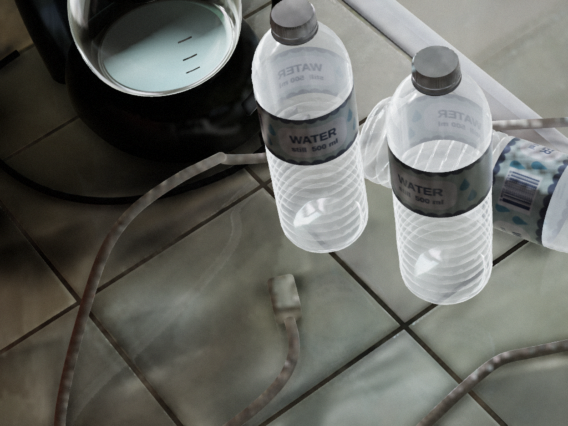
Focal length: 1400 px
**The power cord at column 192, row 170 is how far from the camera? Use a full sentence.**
Relative to the camera, the power cord at column 192, row 170 sits at a depth of 36.8 in.

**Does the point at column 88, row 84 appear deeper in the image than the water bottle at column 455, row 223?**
Yes

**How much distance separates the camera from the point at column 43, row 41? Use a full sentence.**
The range from the camera to the point at column 43, row 41 is 40.8 in.

